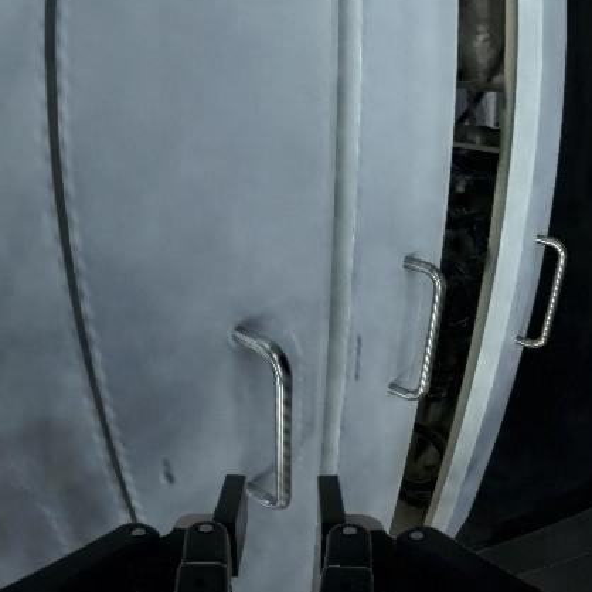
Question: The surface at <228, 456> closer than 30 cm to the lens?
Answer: Yes

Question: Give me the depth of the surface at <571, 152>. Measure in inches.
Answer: 18.3 in

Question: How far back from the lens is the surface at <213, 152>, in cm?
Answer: 16.4 cm

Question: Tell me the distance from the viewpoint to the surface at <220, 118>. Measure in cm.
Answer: 16.2 cm

